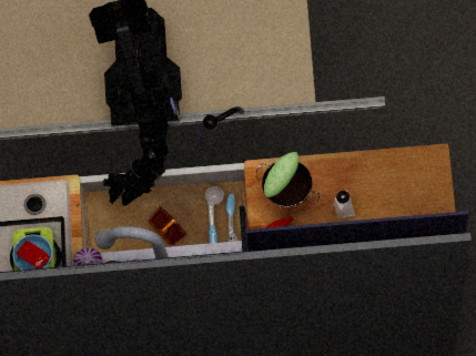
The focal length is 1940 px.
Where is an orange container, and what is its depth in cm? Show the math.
Location: (165, 225)
Endpoints: (153, 213), (180, 240)
Apparent size = sqrt((180 - 153)**2 + (240 - 213)**2) = 38 px
Actual size ~ 7.6 cm
Depth = focal length * actual size / apparent size = 1940 * 7.6 / 38 = 388.0 cm
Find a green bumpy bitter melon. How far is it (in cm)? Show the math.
Location: (281, 170)
Endpoints: (266, 196), (296, 151)
Apparent size = sqrt((296 - 266)**2 + (196 - 151)**2) = 54 px
Actual size ~ 10.6 cm
Depth = focal length * actual size / apparent size = 1940 * 10.6 / 54 = 380.8 cm
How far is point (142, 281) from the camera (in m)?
3.569
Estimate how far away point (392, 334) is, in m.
4.120
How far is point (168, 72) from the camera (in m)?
3.936
